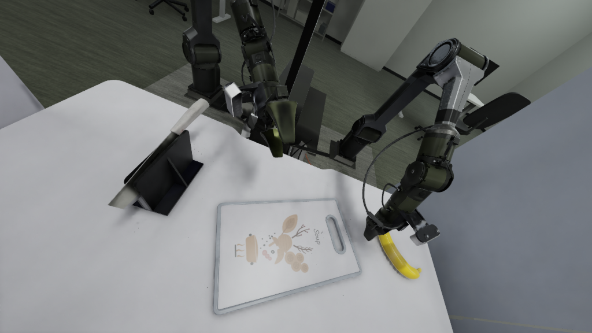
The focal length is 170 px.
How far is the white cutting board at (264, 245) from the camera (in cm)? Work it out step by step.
Actual size ~ 36.3 cm
Opposite edges: (215, 260), (345, 223)
Size in the image = sqrt((345 - 215)**2 + (260 - 223)**2) = 135 px
Depth = focal length * actual size / size in the image = 170 * 36.3 / 135 = 45.7 cm
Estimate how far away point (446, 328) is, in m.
0.47
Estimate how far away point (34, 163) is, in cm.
35.6
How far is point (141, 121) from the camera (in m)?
0.50
